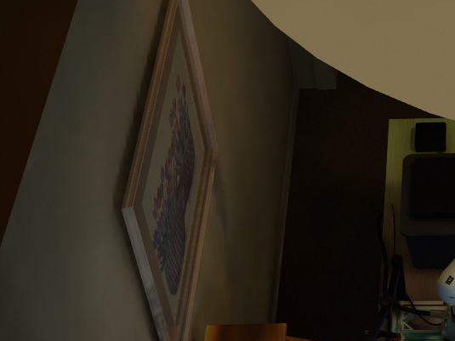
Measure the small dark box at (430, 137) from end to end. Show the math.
Actual span ≈ 12.0 cm
Endpoints: (415, 137), (446, 137)
Apparent span = 446 - 415 = 31 px
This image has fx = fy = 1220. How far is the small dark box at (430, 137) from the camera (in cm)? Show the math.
Depth = focal length * actual span / apparent span = 1220 * 12.0 / 31 = 472.3 cm
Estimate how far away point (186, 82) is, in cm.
365.0
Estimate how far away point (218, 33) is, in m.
4.259
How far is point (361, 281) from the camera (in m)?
5.279
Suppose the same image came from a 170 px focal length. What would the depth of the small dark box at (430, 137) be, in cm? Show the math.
Depth = focal length * actual span / apparent span = 170 * 12.0 / 31 = 65.8 cm
